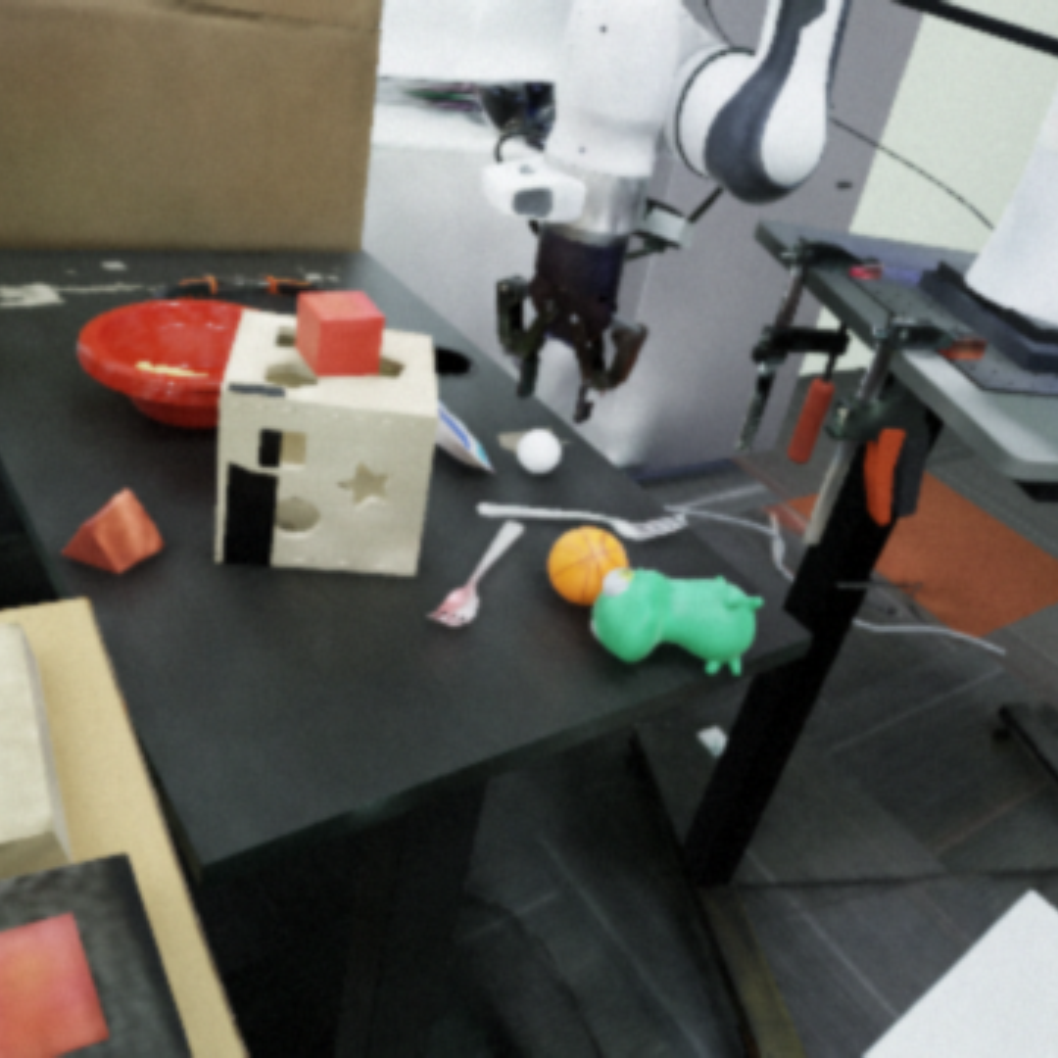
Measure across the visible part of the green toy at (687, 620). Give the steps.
Physical size ≈ 12.3 cm
Endpoints: (594, 607), (754, 630)
Apparent size = √((754 - 594)² + (630 - 607)²) = 162 px
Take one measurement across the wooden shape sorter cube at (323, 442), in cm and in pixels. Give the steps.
Physical size ≈ 14.2 cm
Endpoints: (217, 435), (431, 450)
Apparent size = √((431 - 217)² + (450 - 435)²) = 215 px
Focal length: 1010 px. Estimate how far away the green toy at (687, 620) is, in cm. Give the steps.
Distance = focal length · physical size / apparent size = 1010 · 12.3 / 162 = 76.7 cm
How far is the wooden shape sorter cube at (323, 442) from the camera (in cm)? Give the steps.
Distance = focal length · physical size / apparent size = 1010 · 14.2 / 215 = 66.7 cm
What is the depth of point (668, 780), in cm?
153.6
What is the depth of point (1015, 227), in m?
0.974
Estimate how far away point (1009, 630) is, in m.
2.356
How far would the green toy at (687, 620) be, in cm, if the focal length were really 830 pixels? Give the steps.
Distance = focal length · physical size / apparent size = 830 · 12.3 / 162 = 63.0 cm
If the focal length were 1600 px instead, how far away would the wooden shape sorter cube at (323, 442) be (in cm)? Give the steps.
Distance = focal length · physical size / apparent size = 1600 · 14.2 / 215 = 105.7 cm
